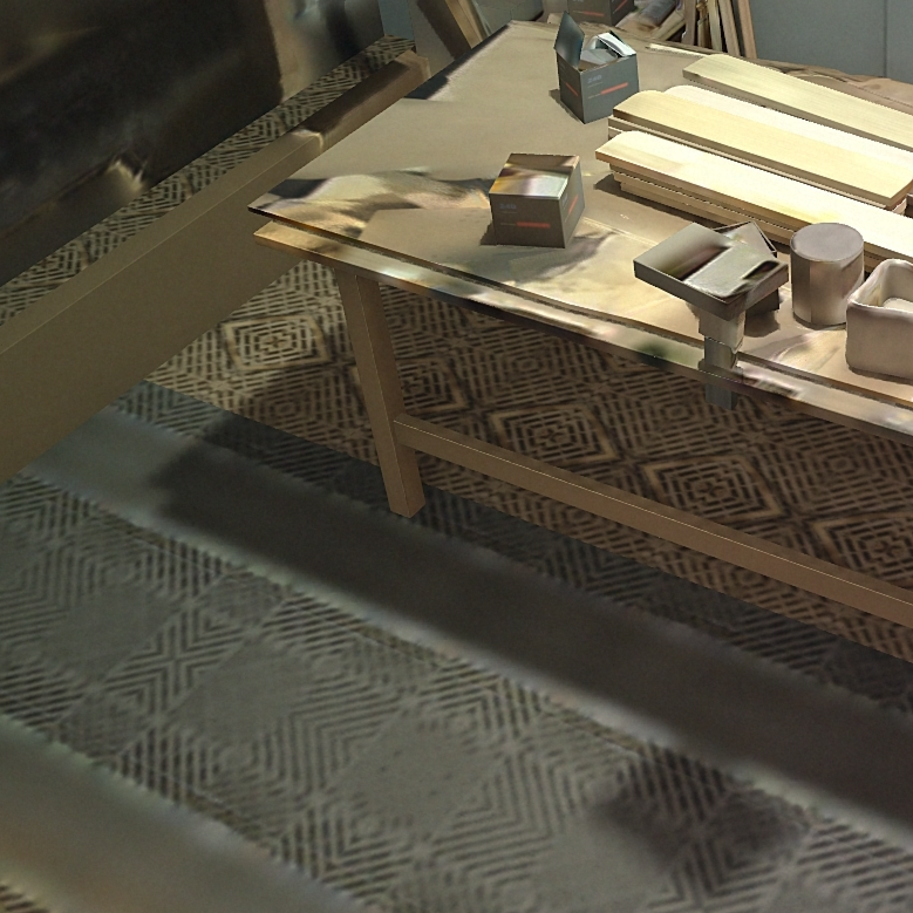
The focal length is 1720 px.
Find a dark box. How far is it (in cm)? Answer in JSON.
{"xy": [542, 203], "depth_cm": 293.0}
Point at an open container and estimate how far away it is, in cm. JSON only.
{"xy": [912, 334], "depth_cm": 256.8}
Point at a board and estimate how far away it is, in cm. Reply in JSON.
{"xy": [771, 155], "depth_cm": 302.4}
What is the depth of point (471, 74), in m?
3.529
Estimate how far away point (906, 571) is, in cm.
336.6
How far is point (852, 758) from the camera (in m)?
3.017
